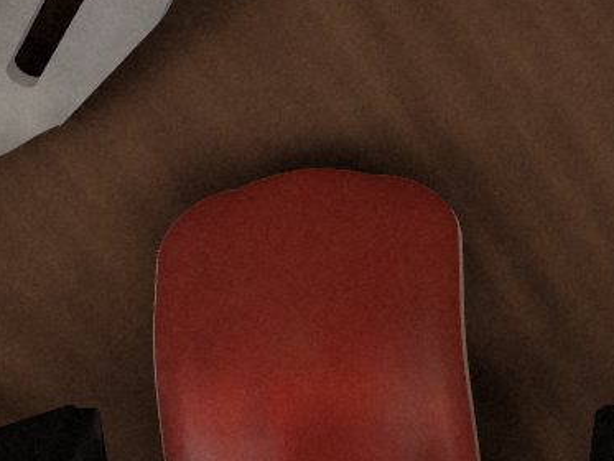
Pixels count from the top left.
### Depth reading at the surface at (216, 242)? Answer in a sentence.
It's roughly 8.4 cm from the lens.

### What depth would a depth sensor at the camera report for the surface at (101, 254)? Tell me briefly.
10.4 cm or so.

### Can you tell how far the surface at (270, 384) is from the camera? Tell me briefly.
Depth: 8.0 cm.

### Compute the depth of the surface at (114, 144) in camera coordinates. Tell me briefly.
About 9.8 cm from the camera.

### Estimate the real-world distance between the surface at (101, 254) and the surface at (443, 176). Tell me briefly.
~3.7 cm

